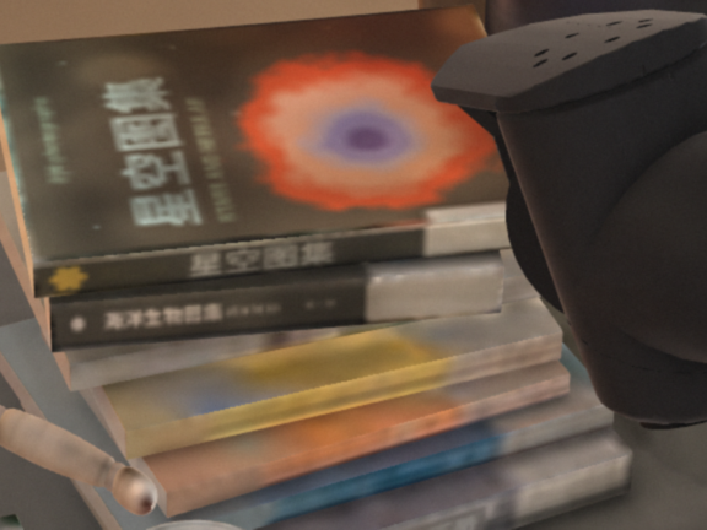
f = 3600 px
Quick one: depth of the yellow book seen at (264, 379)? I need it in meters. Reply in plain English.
Roughly 1.6 m from the viewpoint.
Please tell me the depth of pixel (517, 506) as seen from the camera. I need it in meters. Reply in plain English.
It's 1.7 m away.
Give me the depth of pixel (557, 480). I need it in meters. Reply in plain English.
It's roughly 1.7 m from the lens.
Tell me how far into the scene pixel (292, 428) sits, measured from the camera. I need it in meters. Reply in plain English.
Somewhere near 1.6 m.
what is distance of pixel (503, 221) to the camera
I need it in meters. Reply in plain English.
It's 1.6 m away.
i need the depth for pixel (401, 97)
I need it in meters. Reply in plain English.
I'd estimate 1.7 m.
